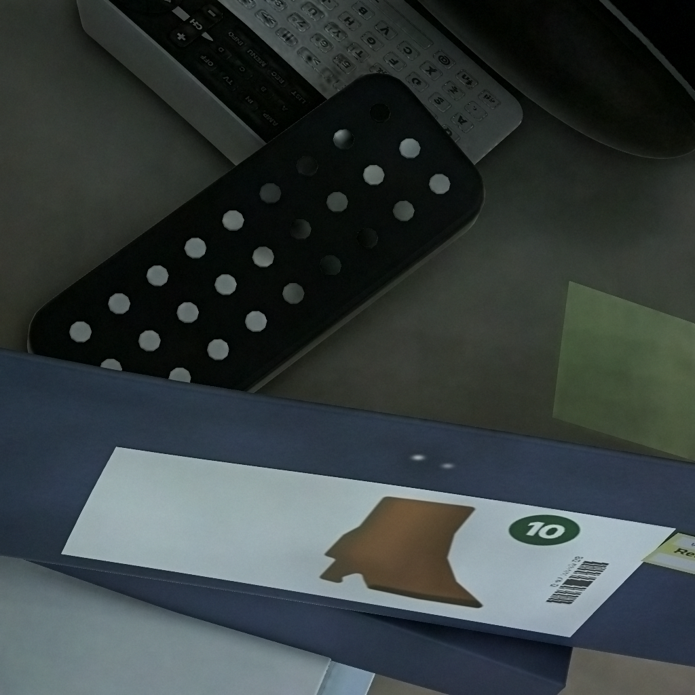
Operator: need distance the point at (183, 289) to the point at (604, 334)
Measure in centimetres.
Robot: 15.1 cm.
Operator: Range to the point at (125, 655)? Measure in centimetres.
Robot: 81.0 cm.
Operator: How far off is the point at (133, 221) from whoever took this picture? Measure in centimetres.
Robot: 84.3 cm.
